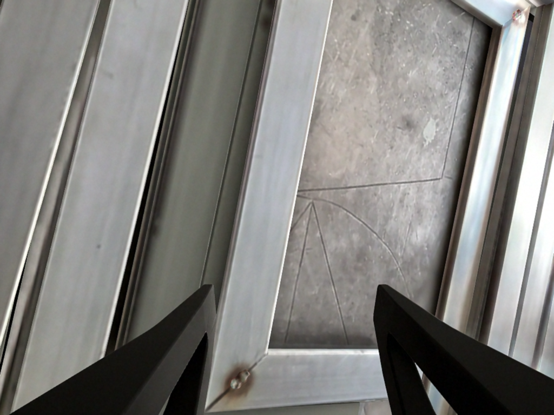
Of the surface at <432, 116> and the surface at <284, 225>, the one with less distance to the fingertips is the surface at <284, 225>.
To bring the tool in line with the surface at <43, 122>, nudge it left.
The axial distance from the jaws to the surface at <43, 122> is 0.102 m.
Judging by the wrist camera, the tool tip reaches alignment with the surface at <43, 122> by moving up.
